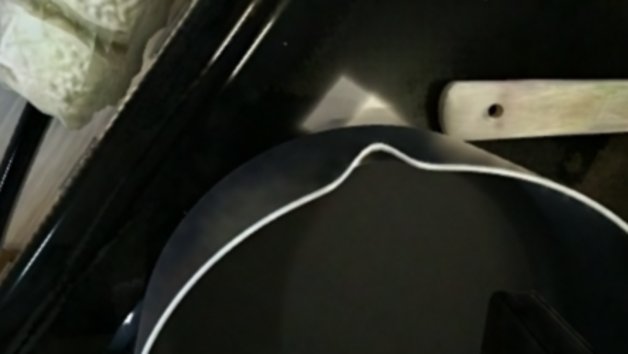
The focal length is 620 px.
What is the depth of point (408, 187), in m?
0.278
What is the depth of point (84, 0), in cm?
31.3
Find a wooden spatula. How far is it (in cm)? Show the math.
Position in the image: (572, 105)
Edges: (558, 79), (559, 134)
Size in the image = √((559 - 558)² + (134 - 79)²) = 55 px
Physical size ≈ 2.5 cm
Depth = focal length · physical size / size in the image = 620 · 2.5 / 55 = 28.2 cm
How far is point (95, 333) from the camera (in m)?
0.310
